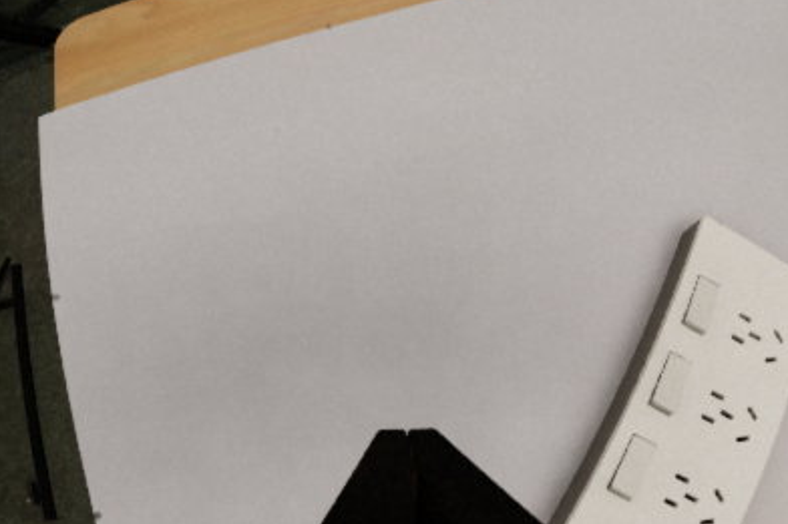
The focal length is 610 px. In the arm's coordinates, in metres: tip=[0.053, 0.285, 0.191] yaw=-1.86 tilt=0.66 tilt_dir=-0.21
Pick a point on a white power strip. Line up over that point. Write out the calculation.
White power strip: at (700, 438)
Where the gripper would land: (389, 458)
Offset right in the picture ≈ 0.149 m
Offset up in the picture ≈ -0.005 m (as if seen from straight overhead; perspective puts the point's pixel above the landing spot)
Picture right, in the arm's axes = (cos(yaw), sin(yaw)) = (cos(-1.86), sin(-1.86)) = (-0.285, -0.958)
Picture up, in the arm's axes = (-sin(yaw), cos(yaw)) = (0.958, -0.285)
Move = offset right * picture right + offset up * picture up = 0.149 * (-0.285, -0.958) + (-0.005) * (0.958, -0.285) = (-0.047, -0.141) m
New position = tip + move = (0.053, 0.285) + (-0.047, -0.141) = (0.006, 0.144) m
Length of the move = sqrt((-0.047)^2 + (-0.141)^2) = 0.149 m
Lined up already (within 0.02 m)? 0.149 >= 0.02, so no
